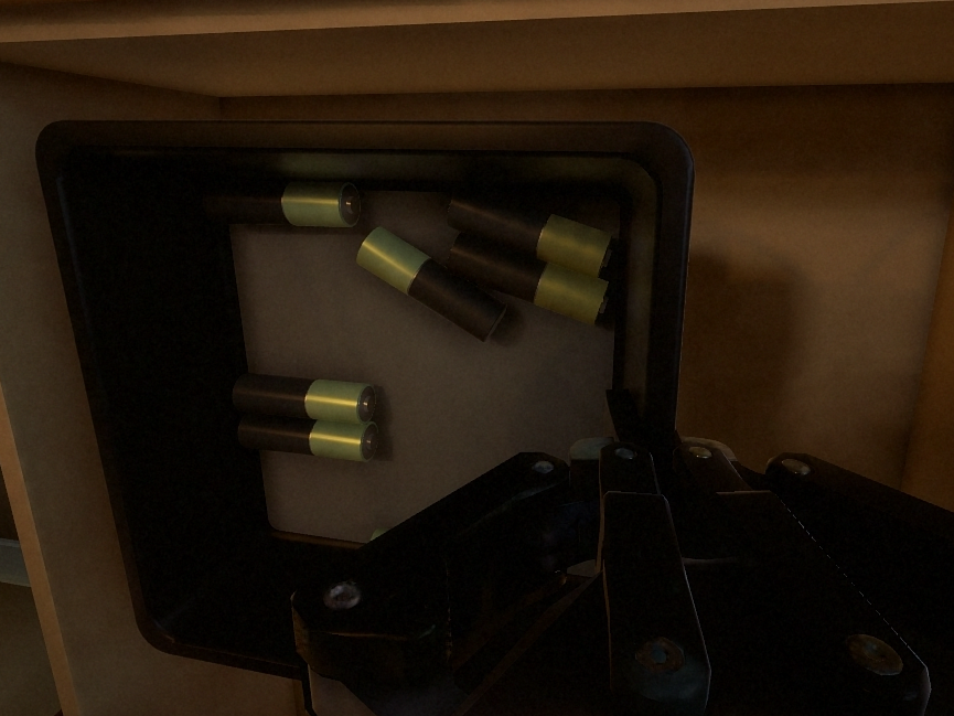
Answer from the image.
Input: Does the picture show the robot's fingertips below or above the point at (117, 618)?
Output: above
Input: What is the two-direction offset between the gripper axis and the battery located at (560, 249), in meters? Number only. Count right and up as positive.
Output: (-0.020, 0.049)
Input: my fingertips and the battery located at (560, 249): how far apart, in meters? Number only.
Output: 0.054
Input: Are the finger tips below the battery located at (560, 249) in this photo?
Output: yes
